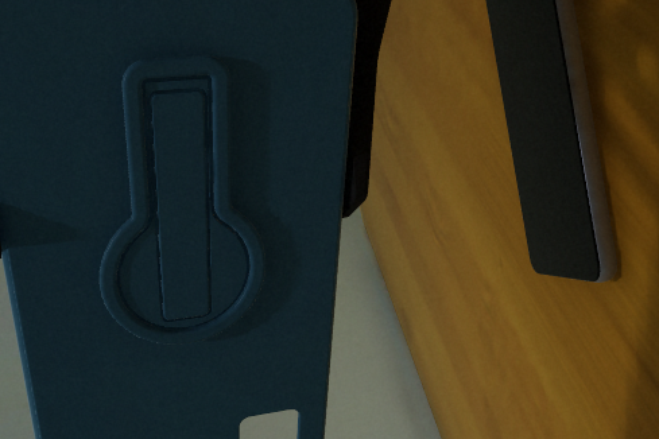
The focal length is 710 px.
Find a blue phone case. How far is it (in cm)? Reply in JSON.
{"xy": [108, 163], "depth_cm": 14.9}
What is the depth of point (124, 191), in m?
0.153
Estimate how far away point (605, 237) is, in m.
0.300
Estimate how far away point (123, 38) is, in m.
0.138
